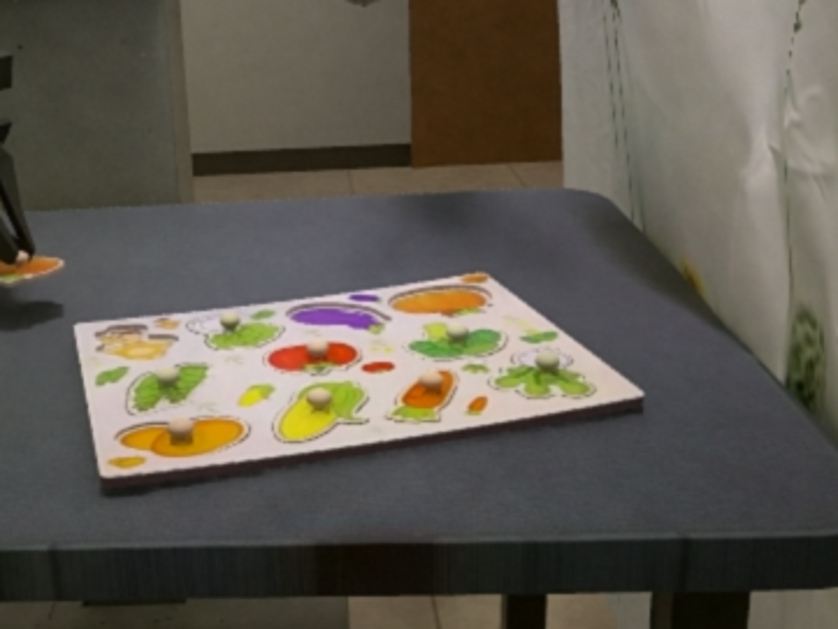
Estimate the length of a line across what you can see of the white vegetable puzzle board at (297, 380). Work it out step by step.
Physical size ~ 29.6 cm
Endpoints: (88, 406), (579, 345)
Apparent size = sqrt((579 - 88)**2 + (406 - 345)**2) = 495 px
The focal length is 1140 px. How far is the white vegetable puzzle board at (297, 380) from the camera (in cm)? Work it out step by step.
Distance = focal length * physical size / apparent size = 1140 * 29.6 / 495 = 68.2 cm
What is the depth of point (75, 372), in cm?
71.6
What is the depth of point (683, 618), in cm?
58.7
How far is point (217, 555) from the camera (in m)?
0.519
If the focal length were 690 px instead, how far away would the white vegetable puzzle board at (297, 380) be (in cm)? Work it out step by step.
Distance = focal length * physical size / apparent size = 690 * 29.6 / 495 = 41.3 cm
